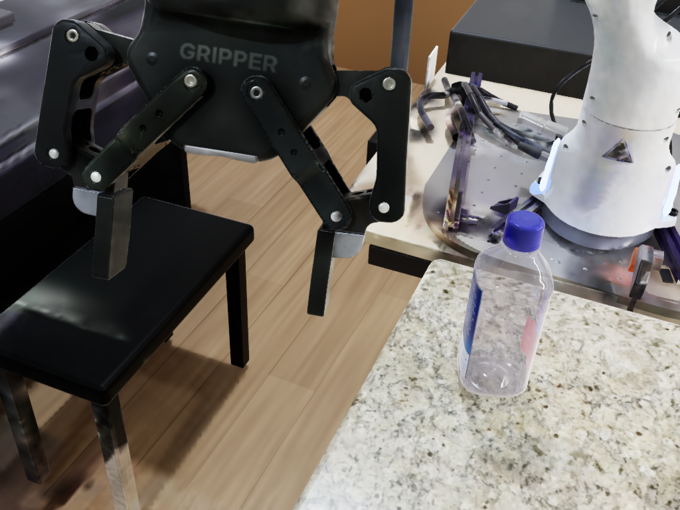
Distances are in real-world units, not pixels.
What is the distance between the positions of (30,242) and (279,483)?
3.226 ft

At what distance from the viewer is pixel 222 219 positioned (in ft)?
5.369

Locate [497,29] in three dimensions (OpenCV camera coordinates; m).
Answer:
(0.293, -0.421, 1.361)

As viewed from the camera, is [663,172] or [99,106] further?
[99,106]

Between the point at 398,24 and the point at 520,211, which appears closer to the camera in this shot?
the point at 520,211

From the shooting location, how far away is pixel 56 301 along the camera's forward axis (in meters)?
1.382

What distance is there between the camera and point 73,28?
282mm

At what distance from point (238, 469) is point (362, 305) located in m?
0.641

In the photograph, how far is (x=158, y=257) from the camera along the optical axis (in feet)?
4.957

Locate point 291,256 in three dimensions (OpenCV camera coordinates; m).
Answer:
(-0.151, 0.005, 2.259)

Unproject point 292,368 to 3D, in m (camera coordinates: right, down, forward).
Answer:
(-0.122, 0.293, 1.875)

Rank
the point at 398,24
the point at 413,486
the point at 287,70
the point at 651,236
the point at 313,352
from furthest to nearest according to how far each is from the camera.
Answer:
the point at 313,352
the point at 398,24
the point at 651,236
the point at 413,486
the point at 287,70

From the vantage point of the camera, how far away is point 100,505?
1.535 metres

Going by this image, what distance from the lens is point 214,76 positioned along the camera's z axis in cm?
28.3

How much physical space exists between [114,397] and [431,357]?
29.92 inches

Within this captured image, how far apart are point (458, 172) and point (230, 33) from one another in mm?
802

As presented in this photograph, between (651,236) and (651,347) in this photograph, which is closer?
(651,347)

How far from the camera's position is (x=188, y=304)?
1419 millimetres

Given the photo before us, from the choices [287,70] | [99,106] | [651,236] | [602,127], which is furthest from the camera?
[99,106]

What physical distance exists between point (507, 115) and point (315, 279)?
1027 millimetres

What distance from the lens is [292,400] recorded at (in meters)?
1.790

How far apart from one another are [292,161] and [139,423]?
1.563m

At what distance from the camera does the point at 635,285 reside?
0.824m
